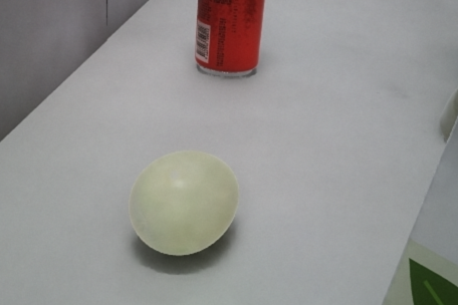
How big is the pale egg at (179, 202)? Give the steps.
Physical span ≈ 5.1 cm
Edge pixels: (128, 202), (239, 202)
Span in pixels = 239 - 128 = 111 px
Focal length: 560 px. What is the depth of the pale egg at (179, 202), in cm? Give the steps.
Distance = focal length · physical span / span in pixels = 560 · 5.1 / 111 = 25.7 cm
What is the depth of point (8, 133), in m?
0.359
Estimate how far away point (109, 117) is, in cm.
39.3
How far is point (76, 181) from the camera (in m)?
0.317
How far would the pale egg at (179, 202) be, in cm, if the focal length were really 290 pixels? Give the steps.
Distance = focal length · physical span / span in pixels = 290 · 5.1 / 111 = 13.3 cm
